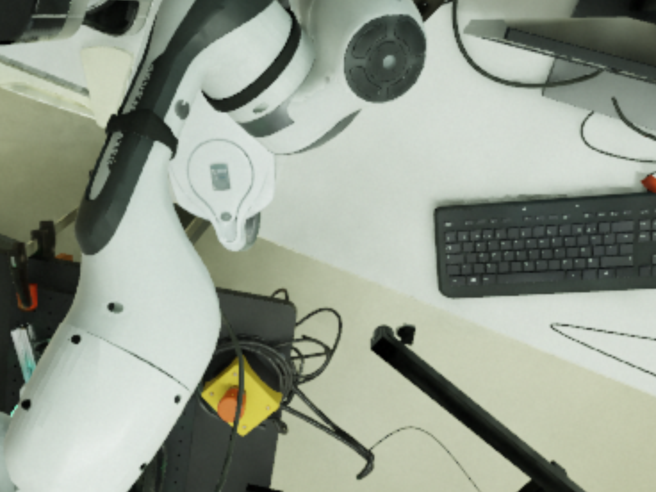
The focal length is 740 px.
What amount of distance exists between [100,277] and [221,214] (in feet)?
1.376

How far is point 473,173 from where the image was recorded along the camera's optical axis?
3.767ft

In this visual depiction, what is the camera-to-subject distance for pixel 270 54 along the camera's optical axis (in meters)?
0.569

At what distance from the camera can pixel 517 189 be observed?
1.151 metres

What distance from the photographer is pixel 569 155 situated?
44.46 inches

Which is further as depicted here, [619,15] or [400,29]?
[619,15]

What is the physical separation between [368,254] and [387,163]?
15.2 cm

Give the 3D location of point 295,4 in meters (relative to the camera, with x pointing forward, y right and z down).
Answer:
(0.658, -0.030, -0.219)

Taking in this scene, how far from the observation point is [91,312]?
0.510 meters

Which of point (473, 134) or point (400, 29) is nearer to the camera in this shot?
point (400, 29)

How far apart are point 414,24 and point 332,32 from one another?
63 mm

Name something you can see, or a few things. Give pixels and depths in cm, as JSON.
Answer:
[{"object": "black keyboard", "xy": [469, 259], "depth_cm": 116.6}]

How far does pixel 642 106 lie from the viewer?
1086 millimetres

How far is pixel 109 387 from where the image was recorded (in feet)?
1.609

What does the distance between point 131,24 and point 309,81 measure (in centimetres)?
45.6

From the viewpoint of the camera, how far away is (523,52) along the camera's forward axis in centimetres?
108.8

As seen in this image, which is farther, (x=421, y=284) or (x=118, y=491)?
(x=421, y=284)

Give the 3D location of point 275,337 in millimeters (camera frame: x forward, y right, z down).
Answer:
(1144, -81, 139)
